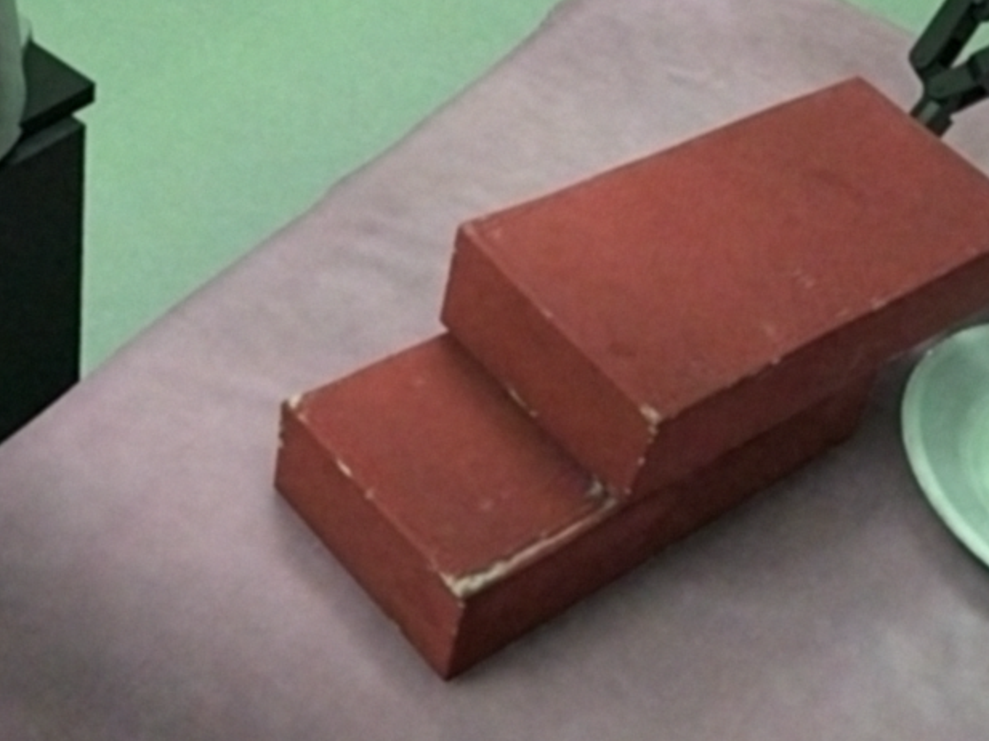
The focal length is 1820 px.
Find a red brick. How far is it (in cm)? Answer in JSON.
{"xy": [568, 313], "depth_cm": 69.4}
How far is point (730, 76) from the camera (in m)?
1.025
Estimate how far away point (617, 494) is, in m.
0.693
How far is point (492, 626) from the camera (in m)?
0.684
